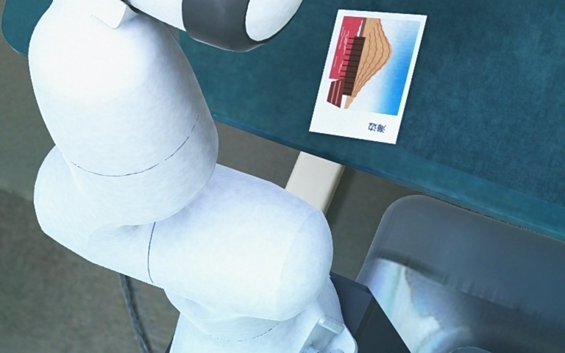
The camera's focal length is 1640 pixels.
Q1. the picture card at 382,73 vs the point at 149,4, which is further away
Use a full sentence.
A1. Of the picture card at 382,73 and the point at 149,4, the one farther from the camera is the picture card at 382,73.

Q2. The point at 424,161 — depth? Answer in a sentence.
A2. The distance from the camera to the point at 424,161 comes out to 5.5ft.

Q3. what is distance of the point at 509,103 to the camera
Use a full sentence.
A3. The point at 509,103 has a depth from the camera of 5.5ft.

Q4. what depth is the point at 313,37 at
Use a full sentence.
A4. The point at 313,37 has a depth from the camera of 5.7ft.

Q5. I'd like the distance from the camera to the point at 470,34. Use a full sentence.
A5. From where the picture was taken, the point at 470,34 is about 5.6ft away.

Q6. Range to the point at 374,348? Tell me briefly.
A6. The point at 374,348 is at a depth of 5.8ft.

